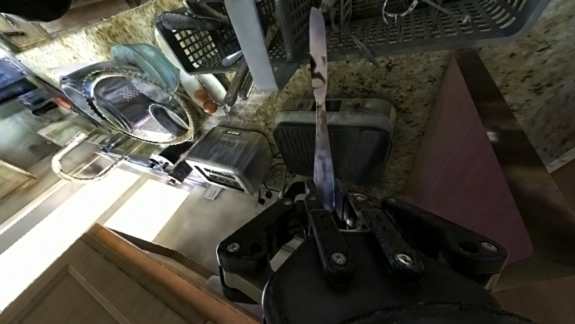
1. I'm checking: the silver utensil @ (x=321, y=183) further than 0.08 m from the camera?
yes
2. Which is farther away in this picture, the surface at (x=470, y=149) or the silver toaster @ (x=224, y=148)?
silver toaster @ (x=224, y=148)
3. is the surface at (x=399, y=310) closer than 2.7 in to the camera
yes
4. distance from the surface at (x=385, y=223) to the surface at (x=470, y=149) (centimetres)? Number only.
21
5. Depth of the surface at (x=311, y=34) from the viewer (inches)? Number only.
8
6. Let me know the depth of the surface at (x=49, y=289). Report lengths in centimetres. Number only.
35
